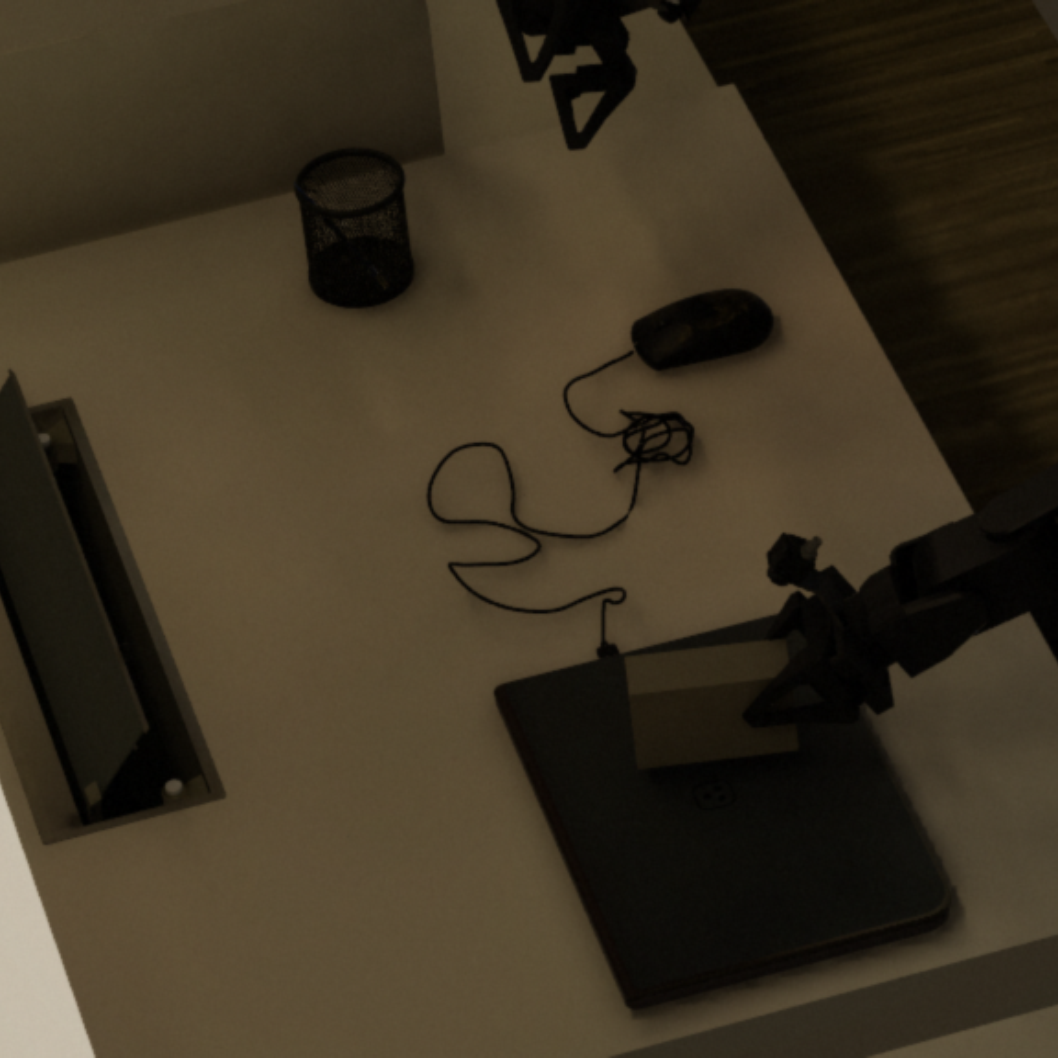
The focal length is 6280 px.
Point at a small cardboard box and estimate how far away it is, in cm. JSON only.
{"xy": [684, 689], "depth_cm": 445.0}
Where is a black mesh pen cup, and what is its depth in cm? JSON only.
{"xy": [359, 291], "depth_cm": 499.3}
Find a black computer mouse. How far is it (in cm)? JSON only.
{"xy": [652, 338], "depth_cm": 491.4}
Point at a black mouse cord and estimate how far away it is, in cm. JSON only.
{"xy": [641, 445], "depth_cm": 478.9}
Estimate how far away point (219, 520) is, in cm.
481.4
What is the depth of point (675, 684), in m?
4.453
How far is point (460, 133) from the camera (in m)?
5.238
